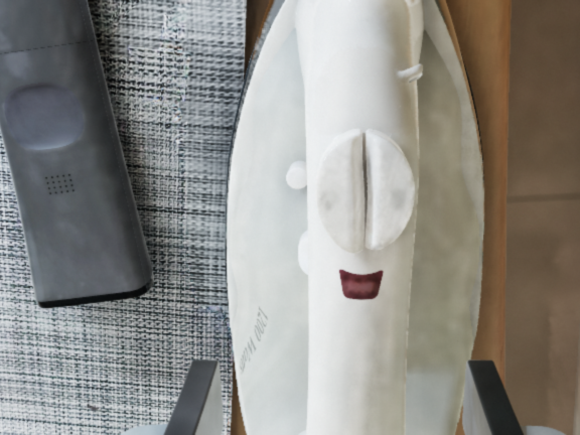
Measured at the fingertips, my distance to pixel [126, 20] is 187 millimeters.
To be level with the dark gray remote control near [55, 125], the gripper must still advance 110 millimeters.
Pixel [492, 196] sits 316 millimeters from the camera.
Along where the gripper points, the separation between its tips and pixel [176, 288] is 134 millimeters.
The lateral move that lines the hand up with the dark gray remote control near [55, 125] is 117 millimeters left.
Relative to the end effector, pixel [492, 196] falls on the right.
